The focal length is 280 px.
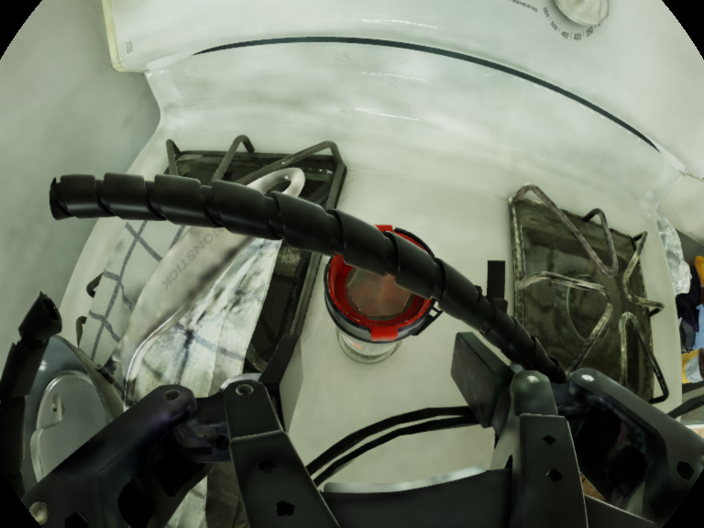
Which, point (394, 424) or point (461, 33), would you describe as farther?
point (461, 33)

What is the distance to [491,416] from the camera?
0.072 metres

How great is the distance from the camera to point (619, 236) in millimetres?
238

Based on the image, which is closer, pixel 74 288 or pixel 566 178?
pixel 74 288

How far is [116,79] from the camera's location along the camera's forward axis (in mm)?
221

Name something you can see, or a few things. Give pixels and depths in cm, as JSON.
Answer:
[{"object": "grate", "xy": [572, 282], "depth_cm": 17.9}]

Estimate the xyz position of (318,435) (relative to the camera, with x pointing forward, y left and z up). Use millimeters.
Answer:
(170, 23, -120)

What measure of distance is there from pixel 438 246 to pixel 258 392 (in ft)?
0.663

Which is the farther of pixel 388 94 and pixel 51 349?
pixel 388 94

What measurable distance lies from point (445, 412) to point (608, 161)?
367 mm

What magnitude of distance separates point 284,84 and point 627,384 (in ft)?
1.684

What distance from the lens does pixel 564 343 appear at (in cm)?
21.4

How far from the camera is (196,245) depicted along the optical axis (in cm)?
10.2

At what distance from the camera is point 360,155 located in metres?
0.278

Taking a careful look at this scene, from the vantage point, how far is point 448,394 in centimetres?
18.1

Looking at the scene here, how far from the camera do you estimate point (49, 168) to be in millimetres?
171

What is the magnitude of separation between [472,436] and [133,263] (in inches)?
11.80

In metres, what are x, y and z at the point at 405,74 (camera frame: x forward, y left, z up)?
(0.232, -0.053, 0.188)
